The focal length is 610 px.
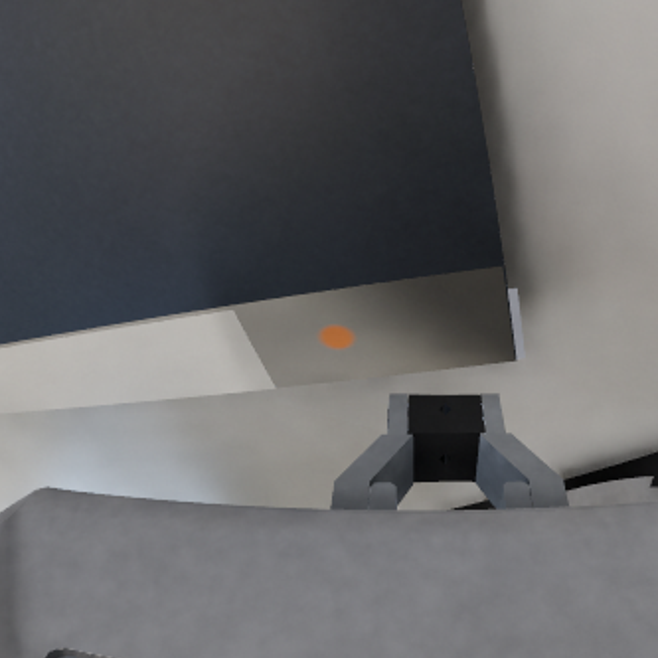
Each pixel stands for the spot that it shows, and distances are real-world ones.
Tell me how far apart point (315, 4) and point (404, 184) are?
0.160 feet

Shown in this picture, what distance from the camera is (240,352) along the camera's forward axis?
19.3 centimetres

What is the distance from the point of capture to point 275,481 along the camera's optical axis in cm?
30.3

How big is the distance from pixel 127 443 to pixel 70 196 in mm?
167

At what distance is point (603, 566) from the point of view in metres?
0.094

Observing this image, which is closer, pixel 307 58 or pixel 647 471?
pixel 307 58

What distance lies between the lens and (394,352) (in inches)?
7.25

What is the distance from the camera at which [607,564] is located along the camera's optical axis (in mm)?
95

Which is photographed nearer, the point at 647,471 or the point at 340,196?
the point at 340,196

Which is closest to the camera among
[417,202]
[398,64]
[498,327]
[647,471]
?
[398,64]

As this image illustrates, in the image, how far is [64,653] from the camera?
0.091 metres

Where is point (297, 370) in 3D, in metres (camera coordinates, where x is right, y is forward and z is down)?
(-0.010, 0.196, 0.013)

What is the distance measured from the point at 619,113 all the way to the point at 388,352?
97 mm

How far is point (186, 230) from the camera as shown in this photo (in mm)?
162

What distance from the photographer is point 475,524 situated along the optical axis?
107mm

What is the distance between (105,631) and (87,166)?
11.4 cm

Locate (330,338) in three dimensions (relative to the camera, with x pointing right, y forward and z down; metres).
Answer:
(0.001, 0.183, 0.003)
